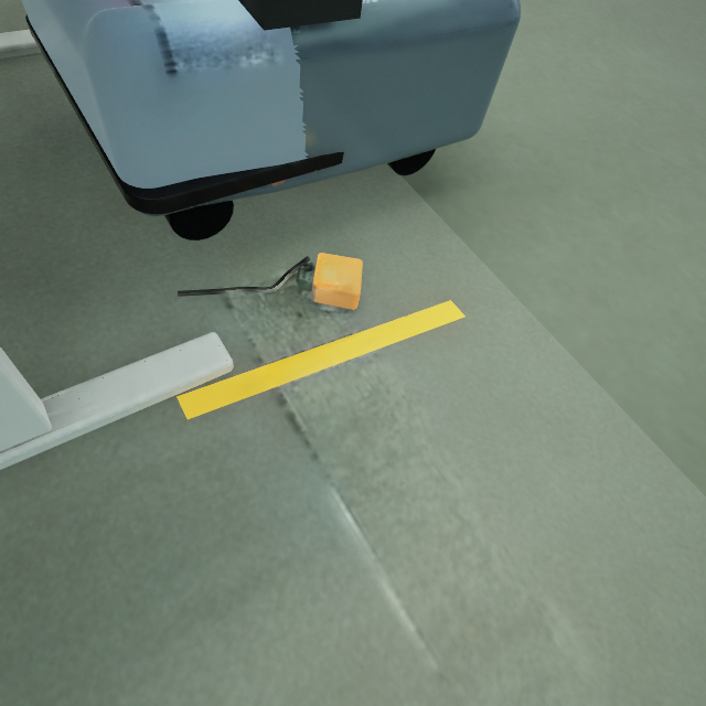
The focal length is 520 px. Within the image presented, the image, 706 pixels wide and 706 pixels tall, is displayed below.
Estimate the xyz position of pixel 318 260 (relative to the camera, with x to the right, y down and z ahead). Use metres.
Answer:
(-0.062, -0.163, 0.921)

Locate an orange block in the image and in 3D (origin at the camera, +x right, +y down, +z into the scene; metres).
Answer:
(342, 276), at (-0.018, -0.134, 0.908)

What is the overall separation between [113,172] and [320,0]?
39.2cm

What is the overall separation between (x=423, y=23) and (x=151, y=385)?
682mm

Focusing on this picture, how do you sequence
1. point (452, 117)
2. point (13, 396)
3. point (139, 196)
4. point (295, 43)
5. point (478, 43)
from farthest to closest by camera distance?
point (452, 117) → point (478, 43) → point (139, 196) → point (295, 43) → point (13, 396)

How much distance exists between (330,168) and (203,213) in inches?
9.37

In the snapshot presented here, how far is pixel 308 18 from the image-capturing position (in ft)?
2.175

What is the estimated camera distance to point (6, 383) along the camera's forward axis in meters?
0.591

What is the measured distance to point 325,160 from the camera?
0.891 m

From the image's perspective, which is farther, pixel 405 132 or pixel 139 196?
pixel 405 132

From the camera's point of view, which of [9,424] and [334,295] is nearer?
[9,424]

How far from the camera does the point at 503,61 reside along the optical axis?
3.093 feet

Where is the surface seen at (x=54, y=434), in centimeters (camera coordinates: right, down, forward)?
(-40.3, 11.0, 70.2)

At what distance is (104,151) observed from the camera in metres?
0.812

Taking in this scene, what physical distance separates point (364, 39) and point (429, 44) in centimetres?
12.5

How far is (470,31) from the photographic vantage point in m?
0.845

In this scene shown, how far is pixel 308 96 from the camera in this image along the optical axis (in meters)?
0.777

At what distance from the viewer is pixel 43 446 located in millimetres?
702
